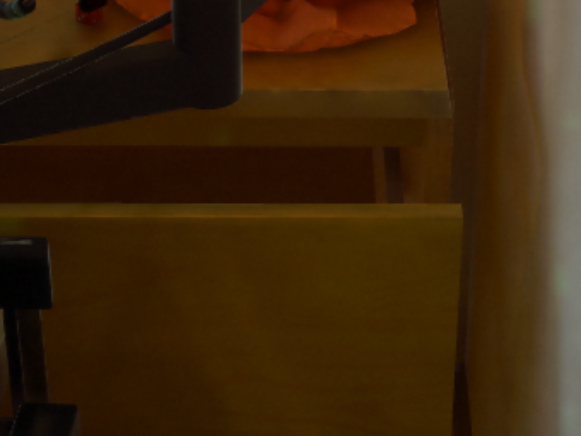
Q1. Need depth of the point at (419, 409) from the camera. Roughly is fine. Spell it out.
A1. One hundred forty-two centimetres.

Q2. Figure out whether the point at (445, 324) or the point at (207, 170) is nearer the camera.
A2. The point at (445, 324).

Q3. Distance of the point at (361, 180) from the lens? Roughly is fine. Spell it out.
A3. One hundred seventy-two centimetres.

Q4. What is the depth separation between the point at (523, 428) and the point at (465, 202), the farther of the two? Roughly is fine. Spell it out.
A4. Forty-nine centimetres.

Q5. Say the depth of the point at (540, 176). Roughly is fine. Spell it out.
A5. One hundred forty-four centimetres.

